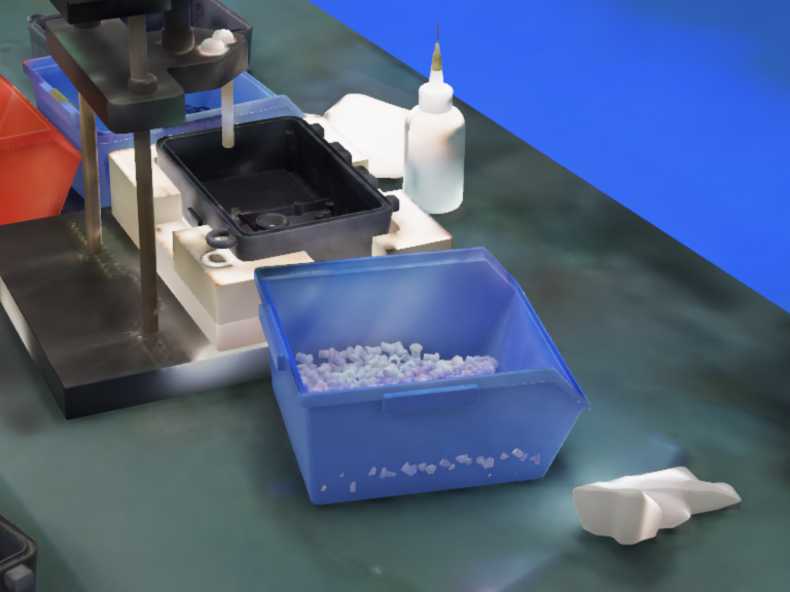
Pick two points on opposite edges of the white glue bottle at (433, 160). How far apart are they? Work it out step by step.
Actual size ≈ 6.3 cm
Edge pixels: (432, 213), (435, 114)
Apparent size = sqrt((435 - 432)^2 + (213 - 114)^2) = 99 px
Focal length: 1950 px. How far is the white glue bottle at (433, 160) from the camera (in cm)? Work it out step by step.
Distance = focal length * actual size / apparent size = 1950 * 6.3 / 99 = 124.1 cm
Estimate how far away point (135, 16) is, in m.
0.93
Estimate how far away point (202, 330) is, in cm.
102.1
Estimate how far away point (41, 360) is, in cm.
100.7
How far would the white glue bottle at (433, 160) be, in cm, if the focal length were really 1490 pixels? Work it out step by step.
Distance = focal length * actual size / apparent size = 1490 * 6.3 / 99 = 94.8 cm
